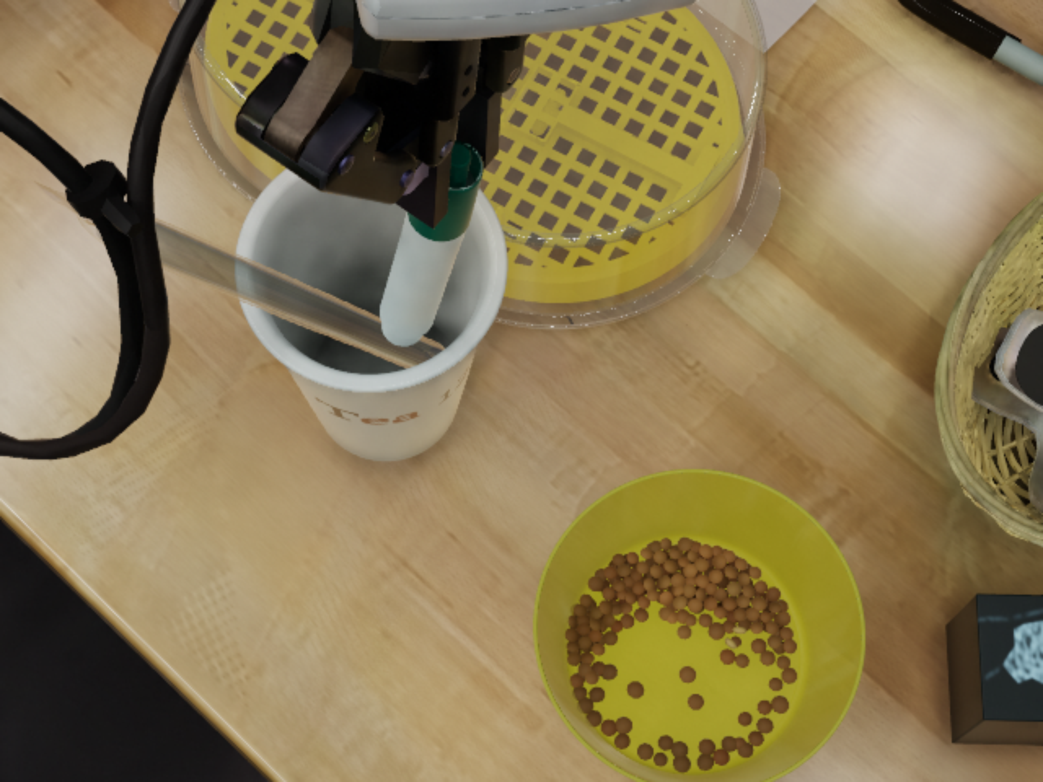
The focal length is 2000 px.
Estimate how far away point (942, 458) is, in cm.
79.4
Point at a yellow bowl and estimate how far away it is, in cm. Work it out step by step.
Location: (766, 535)
Opposite edges: (533, 625), (865, 625)
Size in the image = 865 - 533 = 332 px
Real size ≈ 12.1 cm
Depth = focal length * real size / size in the image = 2000 * 12.1 / 332 = 72.9 cm
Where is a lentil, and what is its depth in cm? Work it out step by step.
Location: (624, 590)
Opposite edges: (608, 563), (646, 608)
Size in the image = sqrt((646 - 608)^2 + (608 - 563)^2) = 59 px
Real size ≈ 2.3 cm
Depth = focal length * real size / size in the image = 2000 * 2.3 / 59 = 78.0 cm
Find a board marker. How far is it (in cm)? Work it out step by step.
Location: (413, 290)
Opposite edges: (389, 275), (443, 292)
Size in the image = sqrt((443 - 389)^2 + (292 - 275)^2) = 57 px
Real size ≈ 1.7 cm
Depth = focal length * real size / size in the image = 2000 * 1.7 / 57 = 59.6 cm
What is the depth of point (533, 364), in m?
0.804
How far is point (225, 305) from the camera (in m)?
0.809
